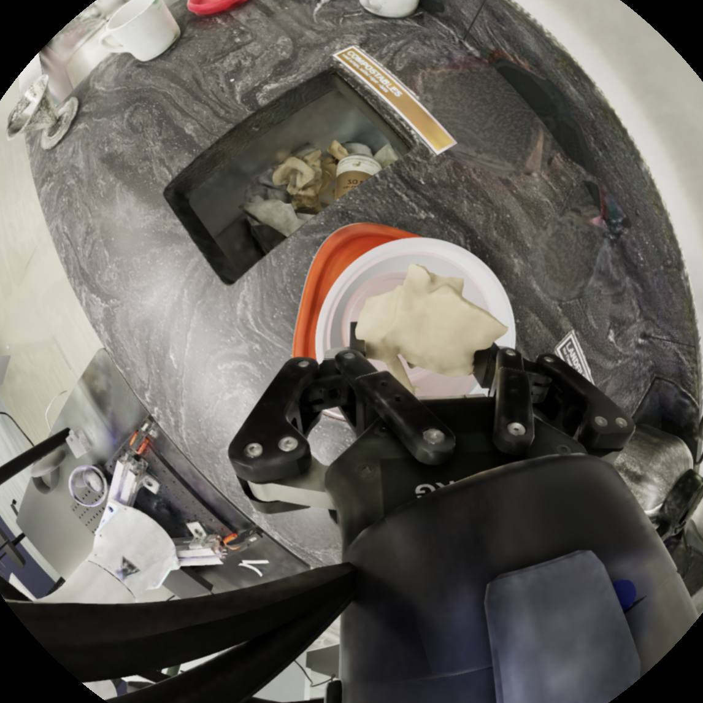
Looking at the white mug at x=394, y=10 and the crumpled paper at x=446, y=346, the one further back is the white mug.
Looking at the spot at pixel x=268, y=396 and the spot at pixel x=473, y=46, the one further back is the spot at pixel x=473, y=46.
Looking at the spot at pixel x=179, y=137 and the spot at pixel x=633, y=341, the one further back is the spot at pixel x=633, y=341.
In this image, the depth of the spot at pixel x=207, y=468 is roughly 313 millimetres.
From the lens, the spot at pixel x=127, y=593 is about 256 millimetres away.
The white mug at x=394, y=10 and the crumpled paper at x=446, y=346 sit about 426 millimetres from each other.
